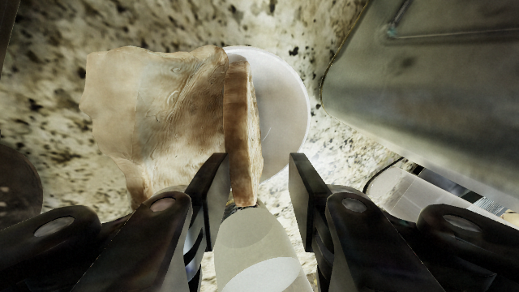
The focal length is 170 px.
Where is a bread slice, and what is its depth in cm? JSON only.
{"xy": [250, 173], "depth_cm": 8.5}
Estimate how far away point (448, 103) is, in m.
0.085
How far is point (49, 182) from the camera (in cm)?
14.6
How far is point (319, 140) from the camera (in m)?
0.225
